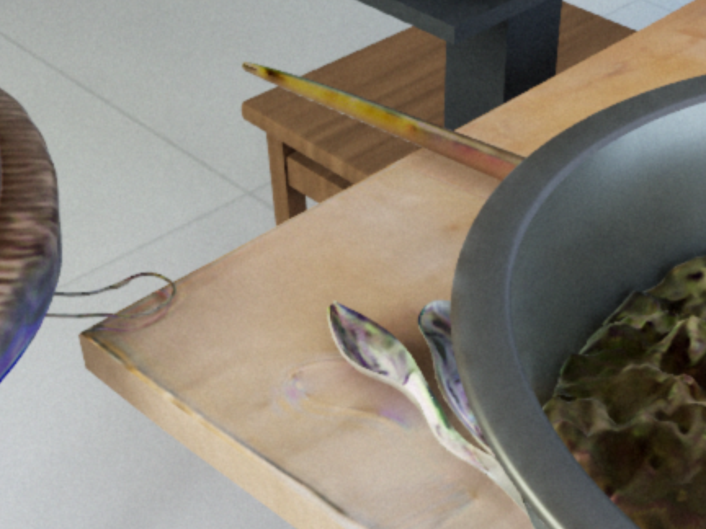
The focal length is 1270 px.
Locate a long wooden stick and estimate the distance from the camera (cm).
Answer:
[466,147], 66.6 cm

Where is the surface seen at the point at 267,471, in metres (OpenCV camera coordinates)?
(-0.034, 0.083, 0.507)

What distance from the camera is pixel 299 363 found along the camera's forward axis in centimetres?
55.8

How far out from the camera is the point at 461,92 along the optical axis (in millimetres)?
912

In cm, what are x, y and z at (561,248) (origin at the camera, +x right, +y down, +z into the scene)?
(7.7, -0.6, 47.2)

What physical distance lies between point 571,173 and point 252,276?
0.19 m

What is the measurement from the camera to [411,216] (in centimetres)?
64.6

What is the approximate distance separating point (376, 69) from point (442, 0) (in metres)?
0.45

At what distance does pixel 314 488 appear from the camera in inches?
19.62

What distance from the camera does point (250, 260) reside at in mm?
619

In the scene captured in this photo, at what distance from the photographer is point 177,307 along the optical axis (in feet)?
1.94

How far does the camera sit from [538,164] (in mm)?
476

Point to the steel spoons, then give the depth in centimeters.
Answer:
(375,363), 54.8 centimeters

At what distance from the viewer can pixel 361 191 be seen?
66.5 centimetres
